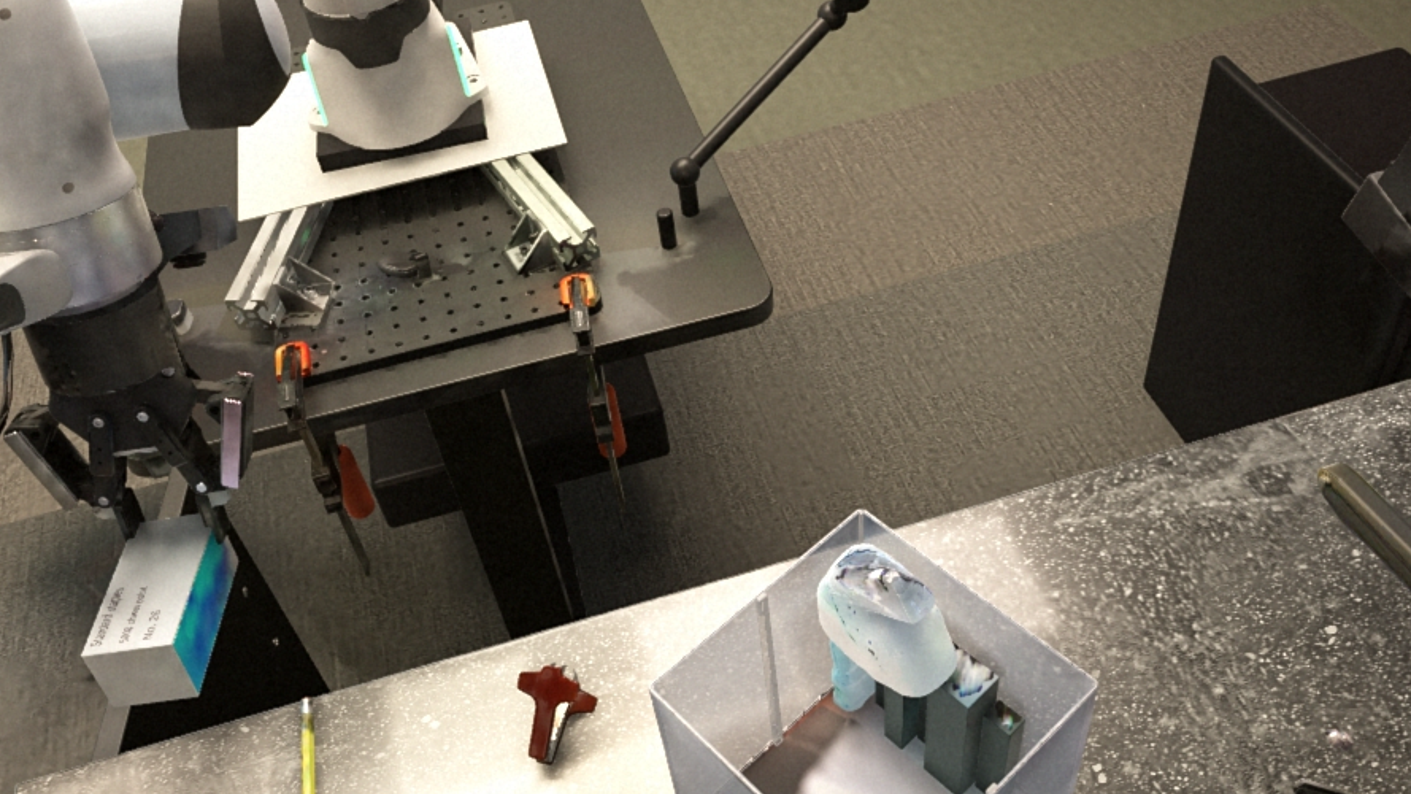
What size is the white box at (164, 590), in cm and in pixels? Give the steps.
True span ≈ 11.8 cm
Endpoints: (131, 704), (188, 514)
Span in the image = sqrt((188 - 131)^2 + (704 - 514)^2) = 198 px
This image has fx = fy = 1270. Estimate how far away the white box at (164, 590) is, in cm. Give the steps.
Depth = focal length * true span / span in the image = 1270 * 11.8 / 198 = 75.7 cm
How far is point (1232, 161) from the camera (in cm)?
162.3
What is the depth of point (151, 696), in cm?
72.3
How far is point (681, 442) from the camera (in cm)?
206.3
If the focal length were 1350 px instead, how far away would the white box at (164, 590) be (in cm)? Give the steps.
Depth = focal length * true span / span in the image = 1350 * 11.8 / 198 = 80.5 cm
